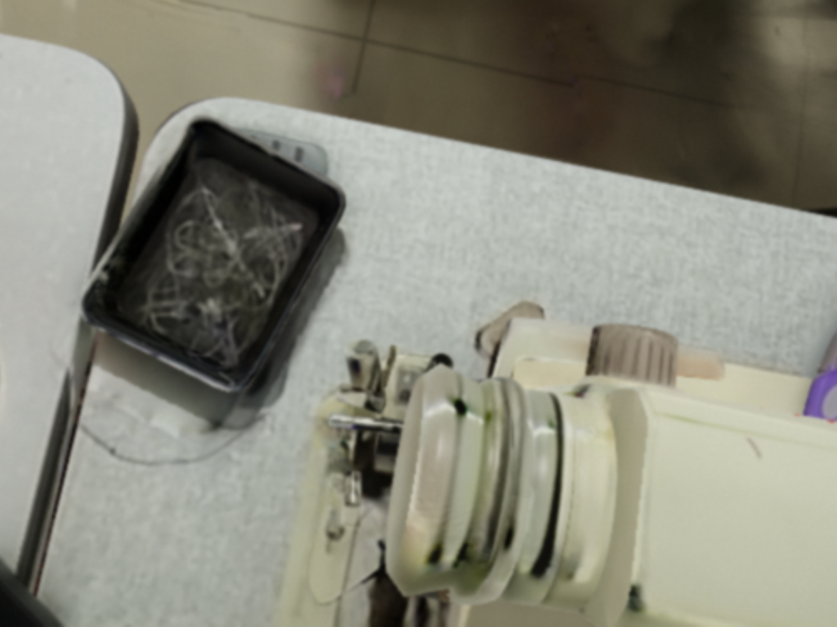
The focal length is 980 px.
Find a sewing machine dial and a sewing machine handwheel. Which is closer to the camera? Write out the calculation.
Sewing machine dial: pixel (621, 346), depth ≈ 38.8 cm
Sewing machine handwheel: pixel (455, 538), depth ≈ 32.3 cm
Comparison: 32.3 < 38.8
Answer: sewing machine handwheel
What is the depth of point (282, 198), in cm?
51.8
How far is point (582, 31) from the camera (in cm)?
134.6
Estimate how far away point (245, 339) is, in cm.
50.1
